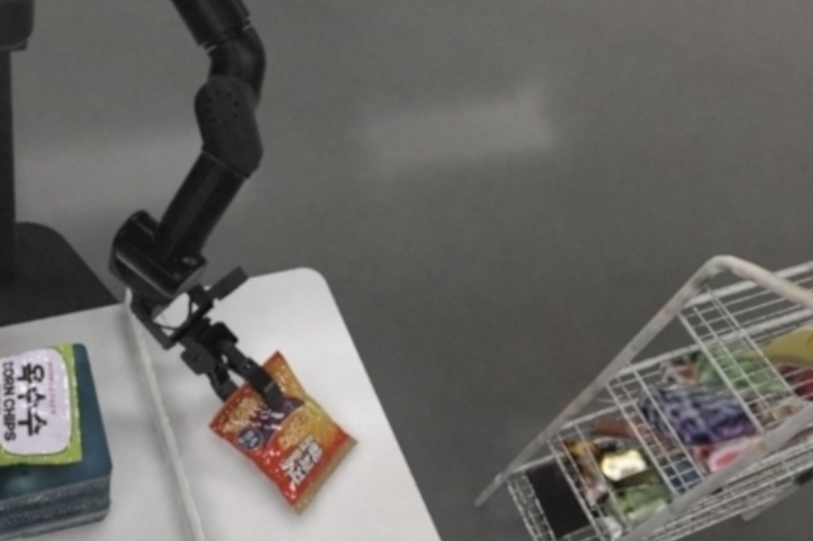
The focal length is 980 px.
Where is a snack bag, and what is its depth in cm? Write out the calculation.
Location: (304, 461)
Edge pixels: (240, 386), (331, 475)
Apparent span = sqrt((331 - 240)^2 + (475 - 386)^2) = 127 px
Actual span: about 19.6 cm
Depth = focal length * actual span / apparent span = 980 * 19.6 / 127 = 151.2 cm
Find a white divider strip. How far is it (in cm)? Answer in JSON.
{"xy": [131, 320], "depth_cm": 161.2}
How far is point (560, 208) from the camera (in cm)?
301.8
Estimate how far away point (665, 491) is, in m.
1.963
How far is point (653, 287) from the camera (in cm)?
288.7
